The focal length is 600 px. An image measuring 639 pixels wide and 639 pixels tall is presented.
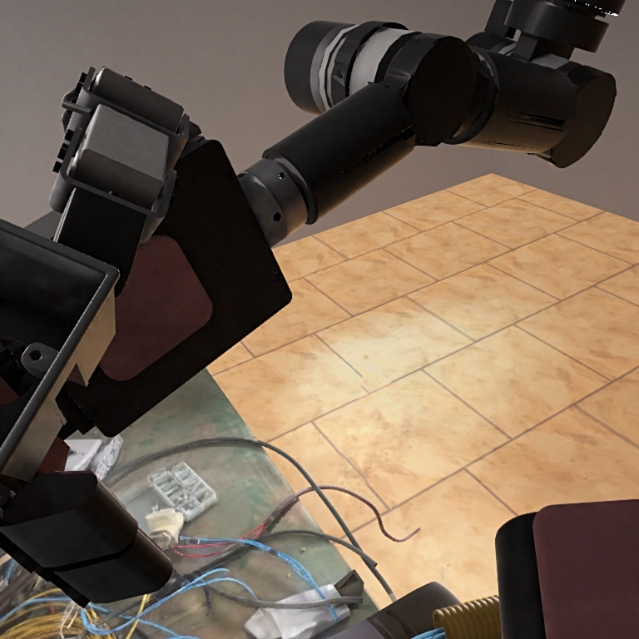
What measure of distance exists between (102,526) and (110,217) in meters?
0.101

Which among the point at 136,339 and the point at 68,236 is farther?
the point at 136,339

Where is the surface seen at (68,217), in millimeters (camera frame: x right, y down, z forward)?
(-79, -32, 187)

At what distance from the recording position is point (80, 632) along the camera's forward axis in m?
0.751

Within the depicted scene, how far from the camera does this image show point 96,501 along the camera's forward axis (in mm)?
191

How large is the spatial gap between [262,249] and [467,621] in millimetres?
246

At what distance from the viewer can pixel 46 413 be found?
0.167 meters

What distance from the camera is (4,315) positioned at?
202mm

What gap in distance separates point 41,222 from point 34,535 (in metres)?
0.157

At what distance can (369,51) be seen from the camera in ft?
1.288

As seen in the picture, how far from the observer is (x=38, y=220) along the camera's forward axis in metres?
0.293

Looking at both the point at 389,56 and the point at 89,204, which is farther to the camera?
the point at 389,56

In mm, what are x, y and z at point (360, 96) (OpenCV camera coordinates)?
(25, -133, 357)

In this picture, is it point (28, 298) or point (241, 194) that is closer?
point (28, 298)

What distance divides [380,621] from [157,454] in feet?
2.346

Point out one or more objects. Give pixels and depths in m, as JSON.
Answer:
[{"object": "black outlet box", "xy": [49, 274], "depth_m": 0.179}, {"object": "dark grey cable", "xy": [225, 557], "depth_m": 0.841}]

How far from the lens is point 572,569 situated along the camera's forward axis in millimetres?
71

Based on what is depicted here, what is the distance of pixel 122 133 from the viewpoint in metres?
0.211
